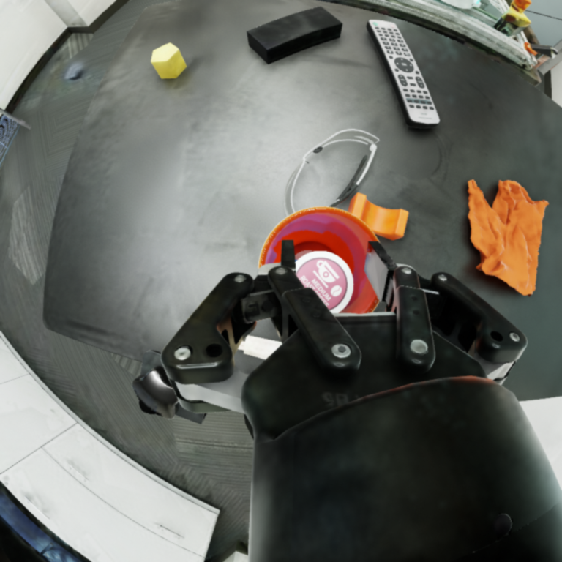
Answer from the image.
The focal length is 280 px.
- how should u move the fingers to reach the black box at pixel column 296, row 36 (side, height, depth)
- Shift 0.011 metres to the left, 0.211 metres up and 0.235 metres forward.
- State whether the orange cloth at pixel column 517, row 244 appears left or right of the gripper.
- I'm going with right.
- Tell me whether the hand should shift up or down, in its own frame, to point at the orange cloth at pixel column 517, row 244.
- For pointing at the orange cloth at pixel column 517, row 244, the required vertical shift in the gripper's frame is down.
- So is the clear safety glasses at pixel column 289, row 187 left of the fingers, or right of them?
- Confirmed: left.
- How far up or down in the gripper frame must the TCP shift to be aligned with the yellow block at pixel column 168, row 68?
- 0.175 metres up in the wrist view.
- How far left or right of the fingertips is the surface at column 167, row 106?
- It comes to 0.182 metres to the left.
